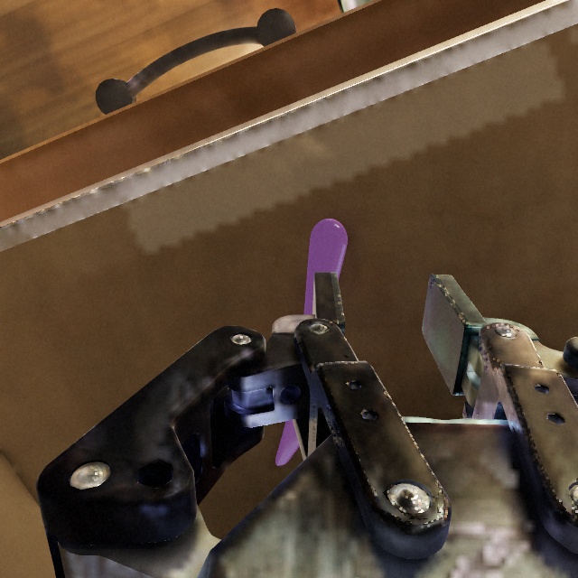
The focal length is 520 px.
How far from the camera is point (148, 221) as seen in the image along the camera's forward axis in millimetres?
306

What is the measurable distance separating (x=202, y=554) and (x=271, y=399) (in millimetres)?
49

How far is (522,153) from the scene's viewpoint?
0.932ft

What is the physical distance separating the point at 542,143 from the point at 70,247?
275mm

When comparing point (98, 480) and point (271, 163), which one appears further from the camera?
point (271, 163)

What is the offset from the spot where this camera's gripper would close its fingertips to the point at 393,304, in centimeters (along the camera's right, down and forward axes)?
(3.4, 0.5, 14.6)

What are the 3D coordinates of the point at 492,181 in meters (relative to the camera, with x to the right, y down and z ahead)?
(0.113, -0.060, 0.290)

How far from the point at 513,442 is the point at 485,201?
0.227 m

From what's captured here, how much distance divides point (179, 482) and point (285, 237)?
0.774 feet

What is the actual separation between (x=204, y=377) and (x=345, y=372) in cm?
2.8

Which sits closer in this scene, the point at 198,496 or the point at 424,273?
the point at 198,496

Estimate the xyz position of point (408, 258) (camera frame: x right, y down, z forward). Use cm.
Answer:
(7.1, -1.8, 30.7)

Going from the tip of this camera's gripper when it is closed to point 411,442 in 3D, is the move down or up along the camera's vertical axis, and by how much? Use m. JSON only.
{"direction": "down", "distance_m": 0.020}

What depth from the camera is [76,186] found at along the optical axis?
0.613 ft

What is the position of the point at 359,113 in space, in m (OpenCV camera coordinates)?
(0.038, -0.094, 0.280)

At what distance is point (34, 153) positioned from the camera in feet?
0.604

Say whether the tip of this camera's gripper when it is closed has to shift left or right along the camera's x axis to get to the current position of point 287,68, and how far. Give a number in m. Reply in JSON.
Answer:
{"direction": "left", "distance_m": 0.030}

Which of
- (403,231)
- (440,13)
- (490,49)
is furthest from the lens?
(403,231)

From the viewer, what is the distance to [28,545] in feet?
1.197

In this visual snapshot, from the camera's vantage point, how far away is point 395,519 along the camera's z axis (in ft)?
0.224

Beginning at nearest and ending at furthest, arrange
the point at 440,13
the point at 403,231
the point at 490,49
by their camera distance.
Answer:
the point at 440,13 < the point at 490,49 < the point at 403,231

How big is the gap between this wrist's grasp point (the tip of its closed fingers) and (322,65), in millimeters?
79

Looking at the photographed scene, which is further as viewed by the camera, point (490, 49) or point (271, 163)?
point (271, 163)

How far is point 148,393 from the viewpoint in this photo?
99mm

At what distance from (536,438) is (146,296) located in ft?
0.893

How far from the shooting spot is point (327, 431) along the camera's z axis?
10.3 cm

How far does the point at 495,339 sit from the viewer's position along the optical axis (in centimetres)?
12.2
